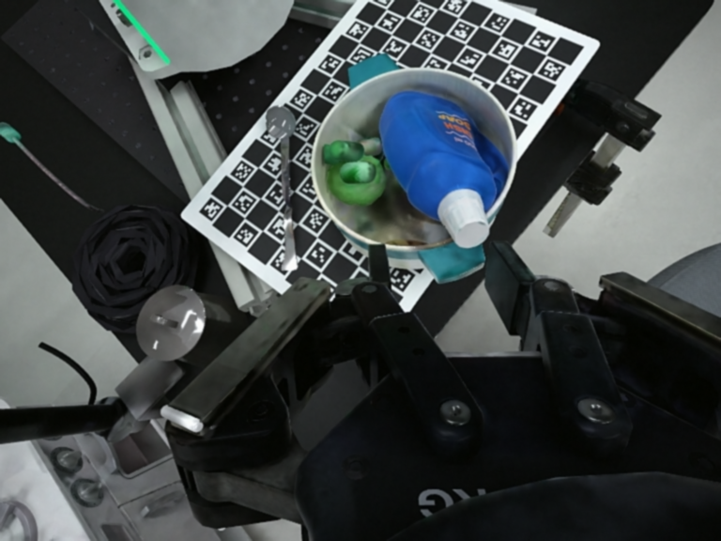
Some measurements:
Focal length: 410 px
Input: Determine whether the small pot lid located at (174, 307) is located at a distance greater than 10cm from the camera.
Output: Yep
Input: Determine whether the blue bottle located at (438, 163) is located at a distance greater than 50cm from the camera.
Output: Nope
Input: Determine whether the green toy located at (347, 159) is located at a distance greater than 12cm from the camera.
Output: Yep
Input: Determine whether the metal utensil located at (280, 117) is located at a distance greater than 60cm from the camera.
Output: Nope
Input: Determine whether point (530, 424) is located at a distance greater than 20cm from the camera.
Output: Nope
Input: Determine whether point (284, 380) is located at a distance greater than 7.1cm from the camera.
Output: Yep
